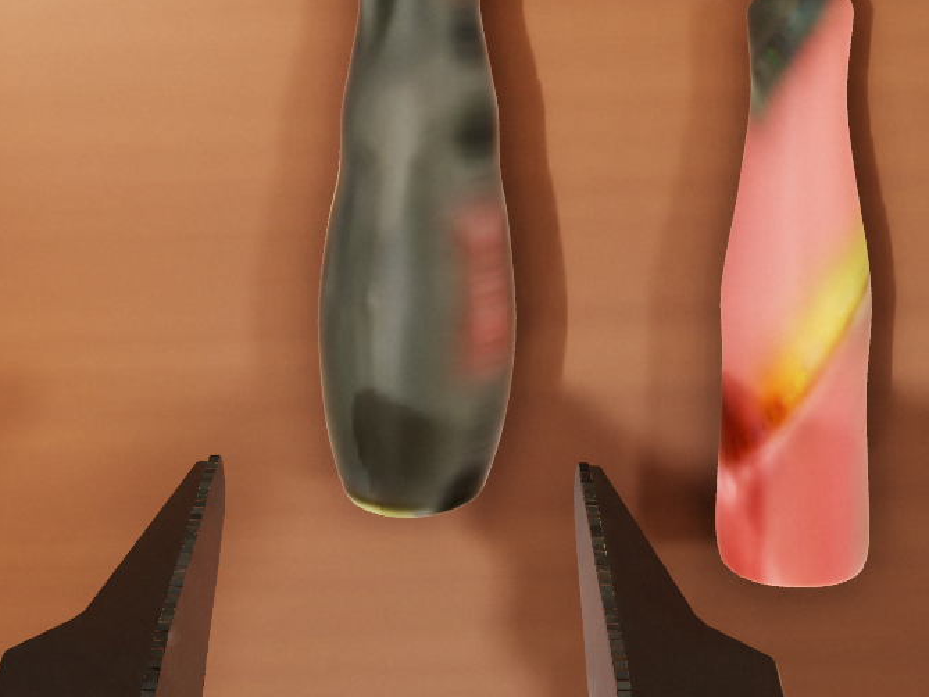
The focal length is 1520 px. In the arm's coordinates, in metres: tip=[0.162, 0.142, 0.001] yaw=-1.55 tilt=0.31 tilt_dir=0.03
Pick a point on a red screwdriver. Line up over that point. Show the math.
Red screwdriver: pixel (785, 288)
Spot straight below the gripper: (406, 396)
Error right in the picture ≈ 0.046 m
Error up in the picture ≈ 0.012 m
Picture right, in the arm's axes = (cos(yaw), sin(yaw)) = (cos(-1.55), sin(-1.55)) = (0.021, -1.000)
Picture up, in the arm's axes = (-sin(yaw), cos(yaw)) = (1.000, 0.021)
Move = error right × picture right + error up × picture up = 0.046 × (0.021, -1.000) + 0.012 × (1.000, 0.021) = (0.013, -0.046) m
Goal = tip + move = (0.162, 0.142) + (0.013, -0.046) = (0.175, 0.096) m
Distance to move = √(0.013² + (-0.046)²) = 0.048 m
Lined up to begin with (within 0.02 m)? 0.048 ≥ 0.02, so no
